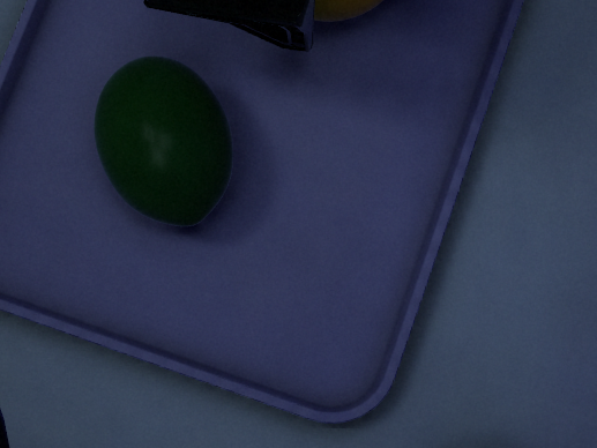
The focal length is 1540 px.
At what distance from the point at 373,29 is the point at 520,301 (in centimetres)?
13.9

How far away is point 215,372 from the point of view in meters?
0.65

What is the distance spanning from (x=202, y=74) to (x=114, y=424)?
0.16 meters

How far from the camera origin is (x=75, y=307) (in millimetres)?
668

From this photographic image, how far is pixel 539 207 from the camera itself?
0.68 metres

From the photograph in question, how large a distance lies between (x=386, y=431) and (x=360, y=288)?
62 mm

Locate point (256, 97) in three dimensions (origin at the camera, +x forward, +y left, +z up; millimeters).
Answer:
(687, 19, 56)

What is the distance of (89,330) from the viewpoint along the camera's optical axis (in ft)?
2.15

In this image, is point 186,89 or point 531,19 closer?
point 186,89

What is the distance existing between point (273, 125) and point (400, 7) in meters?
0.08

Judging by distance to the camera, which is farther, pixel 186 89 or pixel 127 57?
pixel 127 57

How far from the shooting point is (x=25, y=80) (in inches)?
27.20

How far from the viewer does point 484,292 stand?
2.191ft

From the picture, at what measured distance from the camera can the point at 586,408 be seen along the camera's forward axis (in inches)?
25.82

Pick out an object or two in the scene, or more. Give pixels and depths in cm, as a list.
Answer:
- green fruit (150, 152): 62.4 cm

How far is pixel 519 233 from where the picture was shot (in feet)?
2.21

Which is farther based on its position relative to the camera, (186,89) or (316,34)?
(316,34)

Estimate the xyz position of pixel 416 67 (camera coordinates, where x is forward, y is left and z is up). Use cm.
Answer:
(68.8, -5.3, 7.0)
